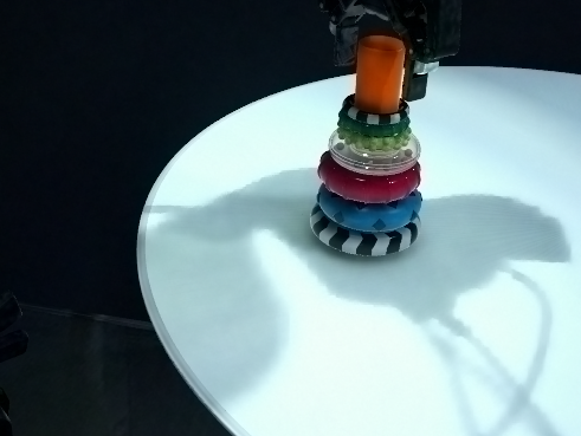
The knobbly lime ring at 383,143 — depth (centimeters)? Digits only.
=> 70
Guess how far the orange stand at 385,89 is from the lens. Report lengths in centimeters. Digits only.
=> 68
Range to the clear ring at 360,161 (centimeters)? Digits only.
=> 70
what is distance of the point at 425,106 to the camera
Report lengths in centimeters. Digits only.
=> 105
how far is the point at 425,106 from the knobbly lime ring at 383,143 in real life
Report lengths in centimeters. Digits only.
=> 38
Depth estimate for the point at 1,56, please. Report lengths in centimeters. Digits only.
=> 202
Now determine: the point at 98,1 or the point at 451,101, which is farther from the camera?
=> point at 98,1
